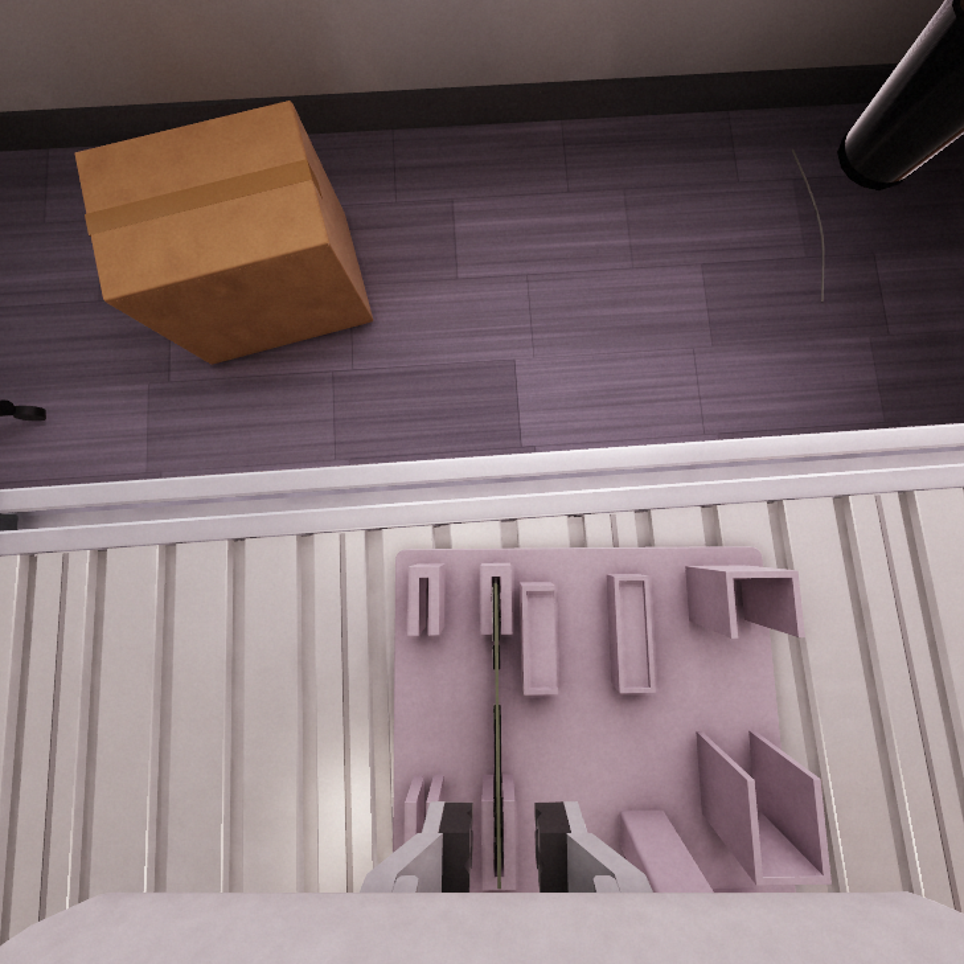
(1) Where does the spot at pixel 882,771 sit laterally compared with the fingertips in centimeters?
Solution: right: 21.8 cm
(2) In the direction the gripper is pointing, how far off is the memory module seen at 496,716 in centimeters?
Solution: 4.8 cm
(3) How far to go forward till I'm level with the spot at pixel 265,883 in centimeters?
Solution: 8.6 cm
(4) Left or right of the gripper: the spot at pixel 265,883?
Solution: left
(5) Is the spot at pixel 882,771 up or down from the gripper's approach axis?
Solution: down
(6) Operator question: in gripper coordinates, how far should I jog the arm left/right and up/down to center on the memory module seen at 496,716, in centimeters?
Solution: left: 0.3 cm / up: 1.4 cm
